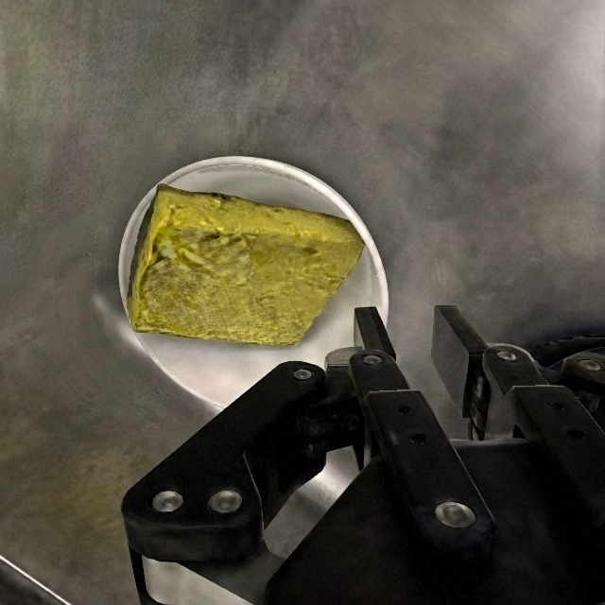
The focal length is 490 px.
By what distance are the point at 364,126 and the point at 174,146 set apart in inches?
3.46

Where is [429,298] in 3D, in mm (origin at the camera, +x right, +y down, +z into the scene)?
(62, -2, 242)

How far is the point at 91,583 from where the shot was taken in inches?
7.55

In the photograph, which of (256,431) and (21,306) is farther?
(21,306)

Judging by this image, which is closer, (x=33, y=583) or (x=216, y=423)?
(x=216, y=423)

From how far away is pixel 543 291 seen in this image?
0.753 ft

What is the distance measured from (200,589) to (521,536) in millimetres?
51

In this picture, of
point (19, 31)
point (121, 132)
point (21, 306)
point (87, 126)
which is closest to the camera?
point (19, 31)

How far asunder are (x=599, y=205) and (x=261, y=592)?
0.677ft

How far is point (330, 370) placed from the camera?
13.5 centimetres

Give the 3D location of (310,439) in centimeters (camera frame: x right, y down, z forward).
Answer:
(0.2, 3.4, 12.4)

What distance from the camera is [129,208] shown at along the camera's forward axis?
0.242 m

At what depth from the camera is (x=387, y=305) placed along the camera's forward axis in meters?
0.194

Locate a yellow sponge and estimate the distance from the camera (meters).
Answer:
(212, 237), 0.176 meters

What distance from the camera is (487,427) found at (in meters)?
0.123

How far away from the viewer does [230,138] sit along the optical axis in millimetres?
232

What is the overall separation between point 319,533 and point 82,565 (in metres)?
0.160

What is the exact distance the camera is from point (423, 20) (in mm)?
196
